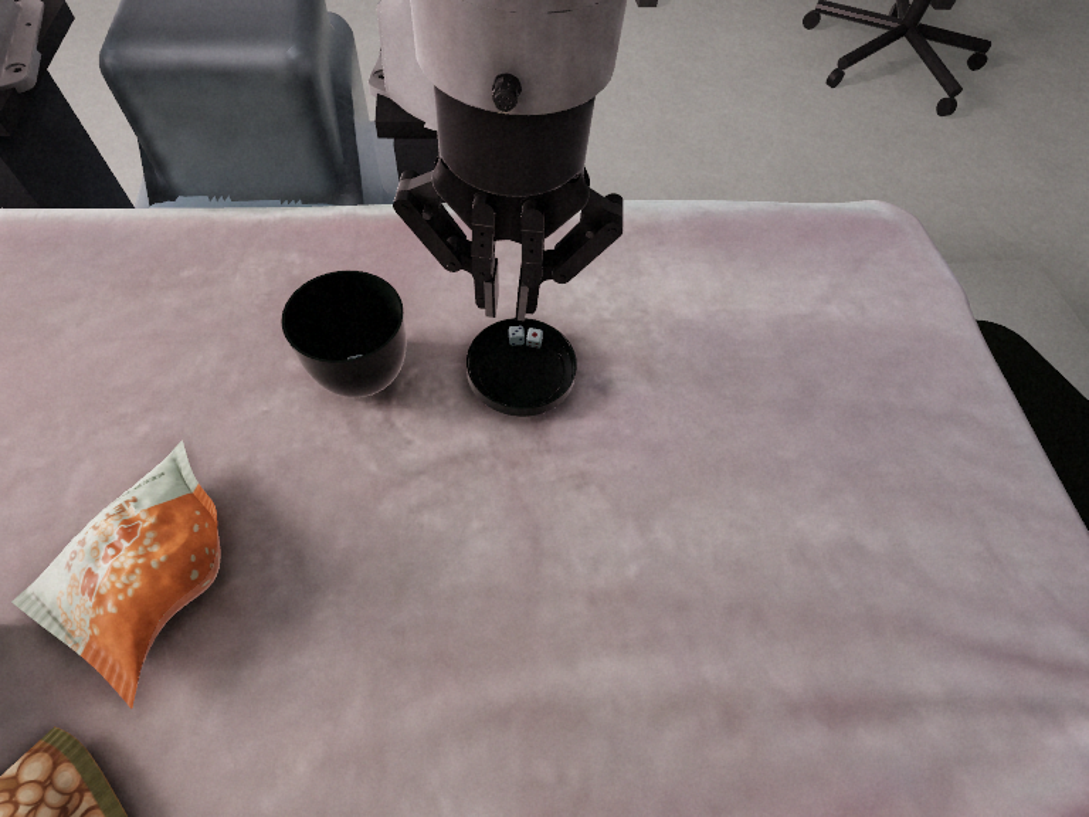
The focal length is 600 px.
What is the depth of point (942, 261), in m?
0.562
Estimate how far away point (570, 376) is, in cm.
45.8
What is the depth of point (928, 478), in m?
0.442
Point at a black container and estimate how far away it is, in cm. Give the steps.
Pixel: (496, 372)
Edge pixels: (466, 367), (577, 367)
Apparent size = 577 - 466 = 111 px
Actual size ≈ 8.3 cm
Distance from the camera = focal length * actual size / apparent size = 600 * 8.3 / 111 = 44.9 cm
